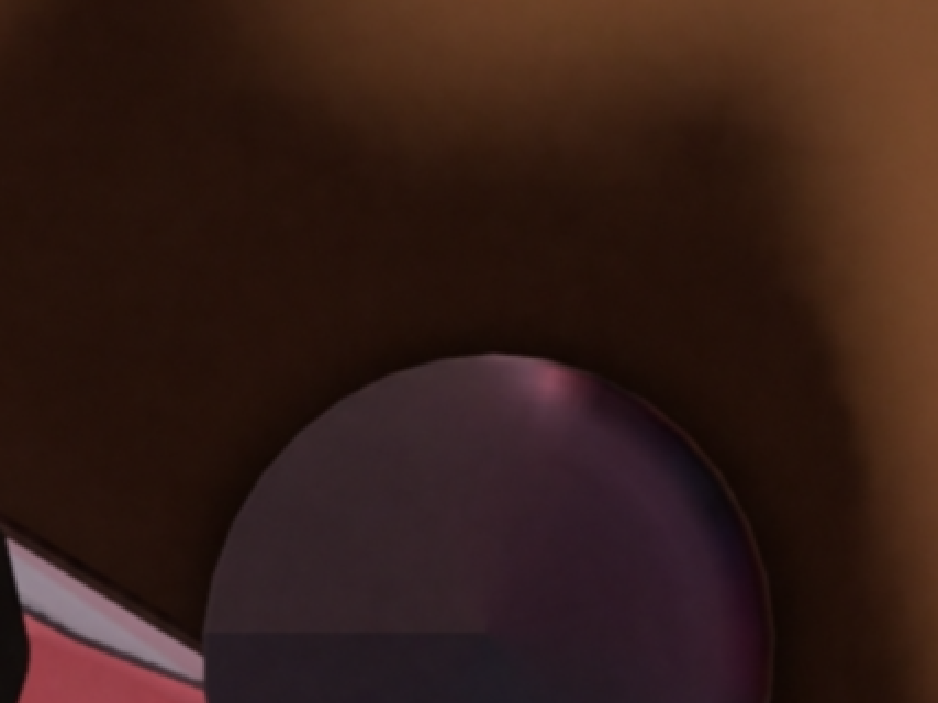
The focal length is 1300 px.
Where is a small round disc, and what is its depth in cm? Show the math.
Pixel: (442, 598)
Edge pixels: (204, 629), (773, 629)
Span in pixels = 773 − 204 = 569 px
Real span ≈ 5.4 cm
Distance = focal length × real span ÷ span in pixels = 1300 × 5.4 ÷ 569 = 12.3 cm
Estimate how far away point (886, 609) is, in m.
0.135
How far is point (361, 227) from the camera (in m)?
0.148
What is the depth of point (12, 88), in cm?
15.3
